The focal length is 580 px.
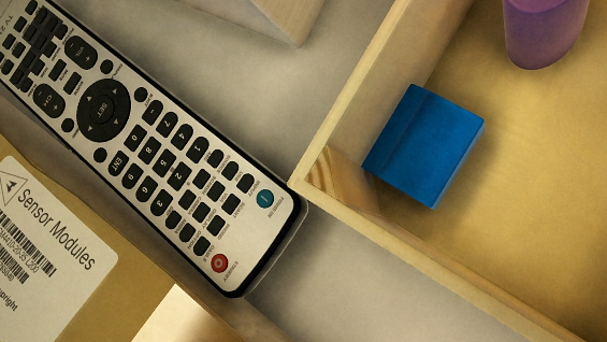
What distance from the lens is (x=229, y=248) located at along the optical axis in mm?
227

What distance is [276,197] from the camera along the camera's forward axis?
22.3cm

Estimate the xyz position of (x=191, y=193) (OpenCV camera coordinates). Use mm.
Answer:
(-46, 9, 235)

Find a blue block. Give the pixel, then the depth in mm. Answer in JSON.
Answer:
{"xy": [420, 130], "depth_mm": 205}

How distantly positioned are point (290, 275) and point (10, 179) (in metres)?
0.12

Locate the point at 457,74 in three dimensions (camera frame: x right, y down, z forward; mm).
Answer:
(59, -37, 223)

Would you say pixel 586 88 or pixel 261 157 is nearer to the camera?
pixel 586 88

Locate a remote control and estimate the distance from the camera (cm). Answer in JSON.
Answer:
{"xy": [74, 96], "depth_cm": 26.7}

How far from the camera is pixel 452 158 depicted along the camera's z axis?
20.2cm

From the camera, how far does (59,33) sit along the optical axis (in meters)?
0.27

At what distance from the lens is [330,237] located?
235mm

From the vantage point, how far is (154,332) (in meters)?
0.20

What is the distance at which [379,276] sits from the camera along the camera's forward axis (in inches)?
8.89

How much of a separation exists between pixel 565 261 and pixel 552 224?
0.043 ft

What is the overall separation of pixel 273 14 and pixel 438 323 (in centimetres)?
13.2

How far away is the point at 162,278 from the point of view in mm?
205

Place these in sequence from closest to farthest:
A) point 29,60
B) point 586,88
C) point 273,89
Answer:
point 586,88, point 273,89, point 29,60

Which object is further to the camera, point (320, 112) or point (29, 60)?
point (29, 60)

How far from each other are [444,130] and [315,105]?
64 mm
